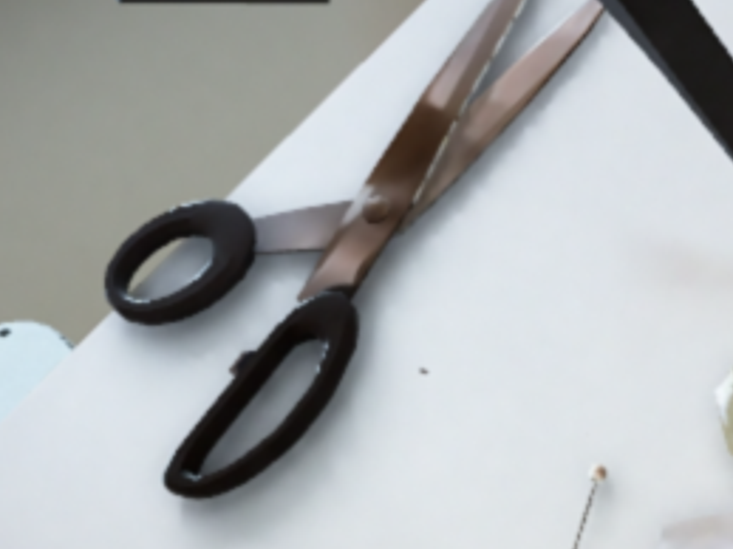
Say the depth of the black handled scissors seen at <440, 117>.
19.9in.
What's the distance to the surface at <222, 476> from the camera position?
18.0in.
Work out whether the surface at <335, 227> or the surface at <38, 346> is the more distant one.
The surface at <38, 346>.
